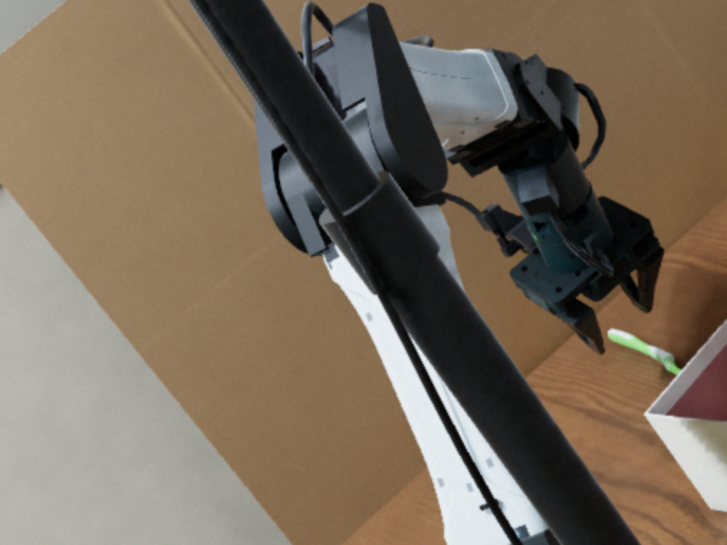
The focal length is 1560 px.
For the log: distance between the spot at pixel (x=144, y=420) and the spot at pixel (x=696, y=426)?
A) 31cm B) 53cm
B)
Need to know the nearer one: the spot at pixel (x=374, y=486) or the spot at pixel (x=696, y=426).
A) the spot at pixel (x=374, y=486) B) the spot at pixel (x=696, y=426)
B)
closest to cam between the spot at pixel (x=211, y=391) and the spot at pixel (x=575, y=539)?
A) the spot at pixel (x=575, y=539) B) the spot at pixel (x=211, y=391)
A)
distance from camera to the spot at pixel (x=283, y=403)?
A) 234cm B) 140cm
B)
Report the point-to-point distance between the spot at pixel (x=211, y=391) and the spot at pixel (x=220, y=153).
A) 38cm B) 21cm
B)
How far are the spot at pixel (x=575, y=539) and the spot at pixel (x=374, y=486) from each other?
A) 146cm B) 87cm C) 244cm D) 410cm
B)
What's the camera depth reading for the spot at pixel (x=144, y=420)?
A) 222cm B) 86cm C) 357cm D) 138cm
D)
